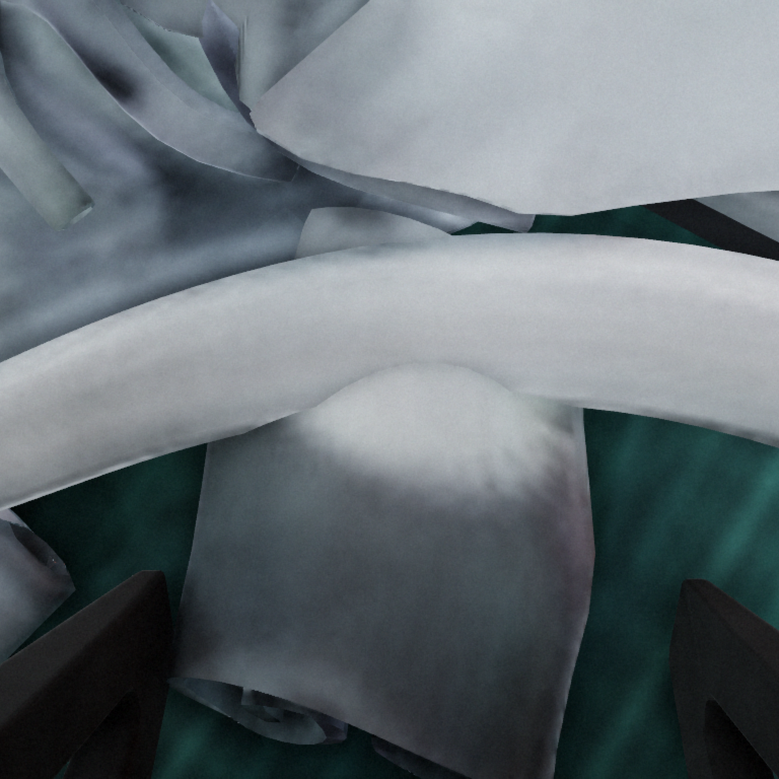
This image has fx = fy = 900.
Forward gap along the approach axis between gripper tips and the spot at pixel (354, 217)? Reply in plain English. About 0.015 meters, forward only.
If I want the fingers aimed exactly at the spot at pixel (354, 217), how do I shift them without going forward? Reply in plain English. 0.008 meters left and 0.048 meters up to line up with the spot at pixel (354, 217).
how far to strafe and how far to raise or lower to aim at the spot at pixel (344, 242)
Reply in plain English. Translate 0.009 meters left and 0.045 meters up.
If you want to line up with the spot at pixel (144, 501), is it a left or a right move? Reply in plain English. For the spot at pixel (144, 501), it's left.
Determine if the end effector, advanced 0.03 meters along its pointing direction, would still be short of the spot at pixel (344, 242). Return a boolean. false
